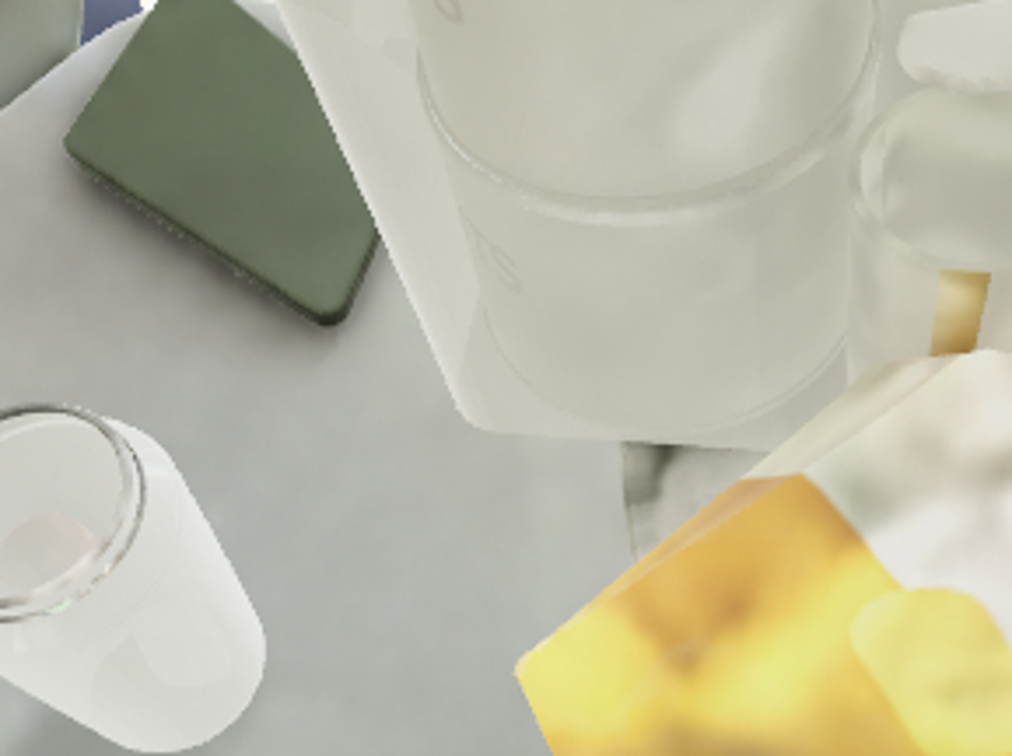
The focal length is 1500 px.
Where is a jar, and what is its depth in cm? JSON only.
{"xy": [5, 530], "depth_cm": 56.7}
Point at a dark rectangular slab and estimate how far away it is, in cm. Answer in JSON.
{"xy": [236, 103], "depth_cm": 72.0}
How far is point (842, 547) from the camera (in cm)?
23.1
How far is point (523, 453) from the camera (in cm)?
63.8
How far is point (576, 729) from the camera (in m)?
0.248
